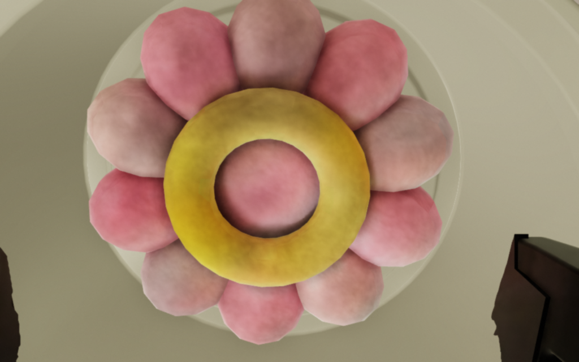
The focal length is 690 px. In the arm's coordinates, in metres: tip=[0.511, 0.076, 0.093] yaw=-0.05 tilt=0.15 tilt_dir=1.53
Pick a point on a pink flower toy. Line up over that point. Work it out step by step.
Pink flower toy: pixel (326, 163)
Spot straight below the gripper: (268, 195)
Error right in the image ≈ 0.010 m
Error up in the image ≈ 0.007 m
Image right, in the arm's axes = (cos(yaw), sin(yaw)) = (cos(-0.05), sin(-0.05)) = (0.999, -0.050)
Image up, in the arm's axes = (-sin(yaw), cos(yaw)) = (0.050, 0.999)
Move = error right × image right + error up × image up = 0.010 × (0.999, -0.050) + 0.007 × (0.050, 0.999) = (0.010, 0.006) m
Target = tip + move = (0.511, 0.076) + (0.010, 0.006) = (0.521, 0.082) m
Distance to move = √(0.010² + 0.006²) = 0.012 m
Lined up before moving (within 0.02 m)? 0.012 < 0.02, so yes
